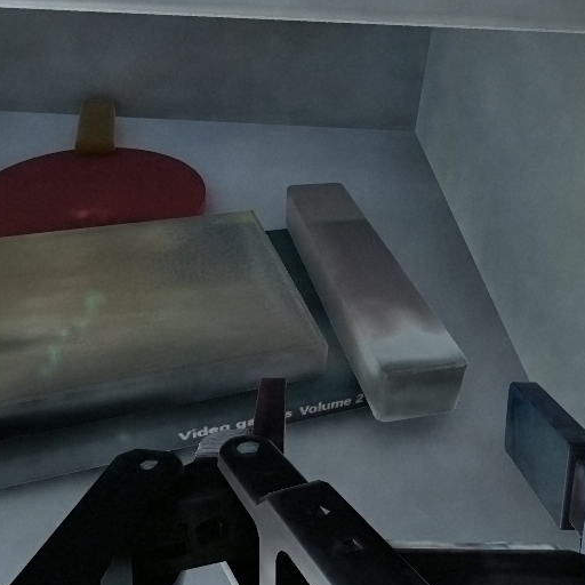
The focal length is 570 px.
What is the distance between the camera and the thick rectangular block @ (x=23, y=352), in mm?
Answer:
217
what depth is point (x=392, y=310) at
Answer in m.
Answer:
0.233
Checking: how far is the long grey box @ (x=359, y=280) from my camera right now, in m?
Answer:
0.250
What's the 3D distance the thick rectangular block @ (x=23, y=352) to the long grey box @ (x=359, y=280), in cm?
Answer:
13.8
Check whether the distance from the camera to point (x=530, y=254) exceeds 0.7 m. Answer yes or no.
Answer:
no
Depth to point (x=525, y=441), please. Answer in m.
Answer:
0.149
